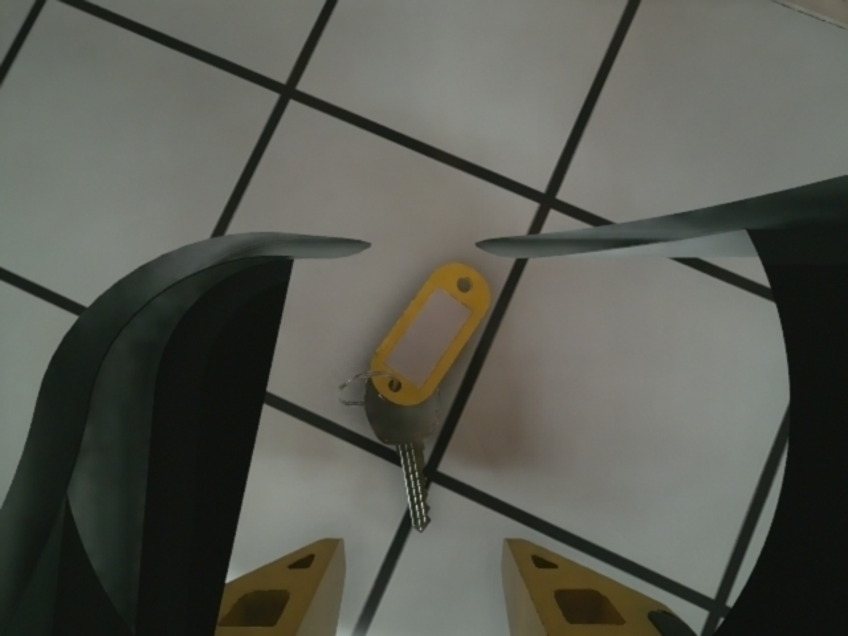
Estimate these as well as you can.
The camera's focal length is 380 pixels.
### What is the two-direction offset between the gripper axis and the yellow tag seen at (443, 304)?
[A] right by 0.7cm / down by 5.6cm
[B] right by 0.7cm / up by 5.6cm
B

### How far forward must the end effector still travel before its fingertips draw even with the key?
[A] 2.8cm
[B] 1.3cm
A

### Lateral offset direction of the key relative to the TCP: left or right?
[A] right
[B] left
B

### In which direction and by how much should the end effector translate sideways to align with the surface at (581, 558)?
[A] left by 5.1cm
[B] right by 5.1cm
B

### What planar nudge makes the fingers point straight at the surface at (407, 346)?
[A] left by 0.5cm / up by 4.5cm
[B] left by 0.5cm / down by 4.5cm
A

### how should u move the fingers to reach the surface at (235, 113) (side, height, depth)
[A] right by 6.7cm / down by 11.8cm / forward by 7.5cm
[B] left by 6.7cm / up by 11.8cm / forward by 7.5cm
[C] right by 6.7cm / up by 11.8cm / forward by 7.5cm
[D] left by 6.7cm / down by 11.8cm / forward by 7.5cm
B

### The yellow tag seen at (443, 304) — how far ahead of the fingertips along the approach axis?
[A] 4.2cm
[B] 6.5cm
A

